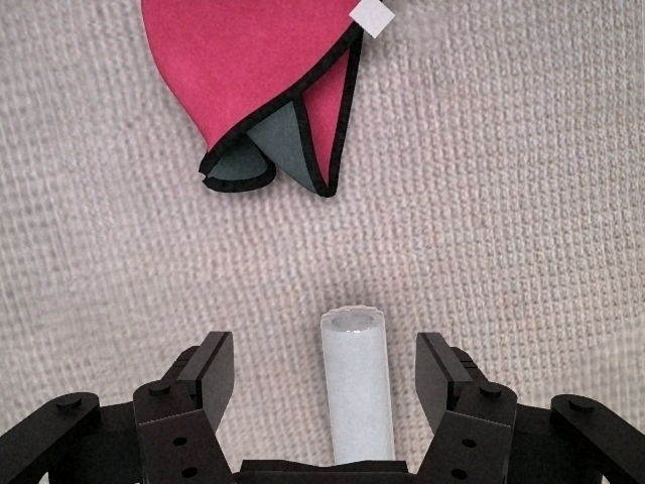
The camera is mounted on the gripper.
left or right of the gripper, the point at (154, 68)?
Left.
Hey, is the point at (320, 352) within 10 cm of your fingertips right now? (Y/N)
N.
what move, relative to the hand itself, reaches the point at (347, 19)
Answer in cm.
1.3 cm to the right, 15.0 cm up and 14.7 cm forward.
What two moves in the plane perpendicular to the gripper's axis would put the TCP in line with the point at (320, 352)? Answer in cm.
0.3 cm to the left and 7.9 cm down.
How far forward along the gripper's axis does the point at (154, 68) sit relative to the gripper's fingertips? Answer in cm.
18.1 cm.
